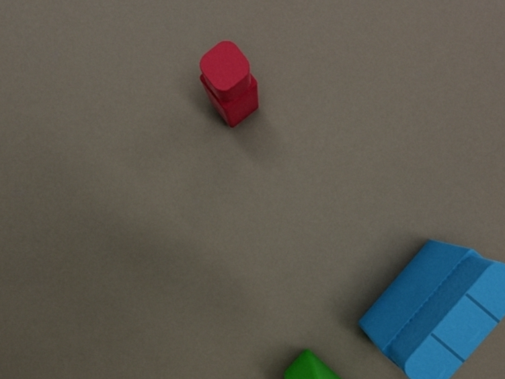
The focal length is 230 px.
How far away from the viewer does the blue block at <452, 325> sit?
Around 14.0 cm.
Length of the blue block at <452, 325>?
I'd put the blue block at <452, 325> at 8.7 cm.
